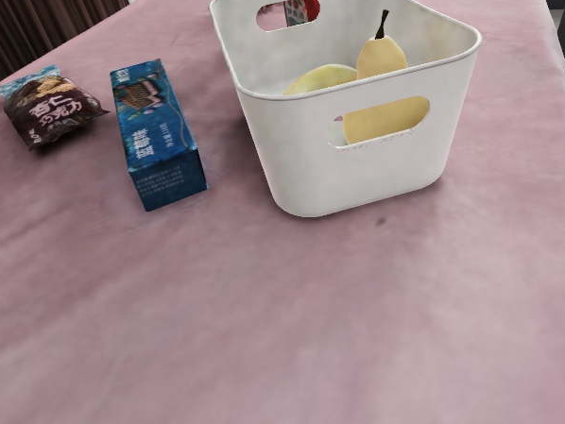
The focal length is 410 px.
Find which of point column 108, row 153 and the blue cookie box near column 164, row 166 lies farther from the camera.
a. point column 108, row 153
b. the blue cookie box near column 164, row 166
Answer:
a
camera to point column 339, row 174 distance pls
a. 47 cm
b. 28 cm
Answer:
b
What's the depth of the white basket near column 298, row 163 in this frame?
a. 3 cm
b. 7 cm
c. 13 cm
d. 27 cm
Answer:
d
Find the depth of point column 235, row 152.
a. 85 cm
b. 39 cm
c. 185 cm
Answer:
b
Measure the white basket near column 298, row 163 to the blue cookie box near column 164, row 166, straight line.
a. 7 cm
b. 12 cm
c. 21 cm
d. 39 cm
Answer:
b
